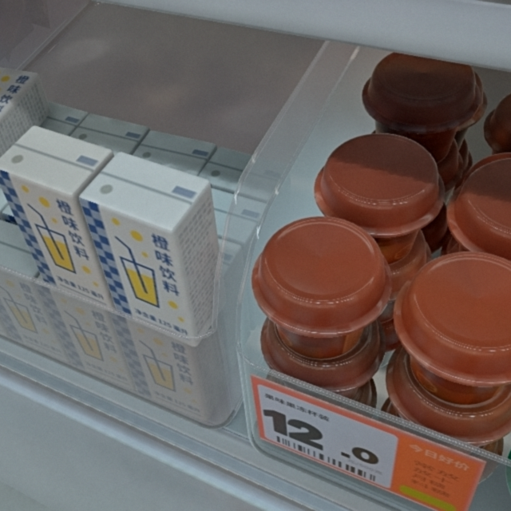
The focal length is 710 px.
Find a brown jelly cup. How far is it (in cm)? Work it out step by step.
Position in the image: (311, 285)
Endpoints: (284, 226), (360, 336)
Apparent size = √((360 − 284)² + (336 − 226)²) = 134 px
True size ≈ 5.9 cm
Distance from the camera = focal length × true size ÷ apparent size = 710 × 5.9 ÷ 134 = 31.3 cm
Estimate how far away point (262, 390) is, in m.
0.34
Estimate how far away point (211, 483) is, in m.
0.49
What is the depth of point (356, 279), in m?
0.29
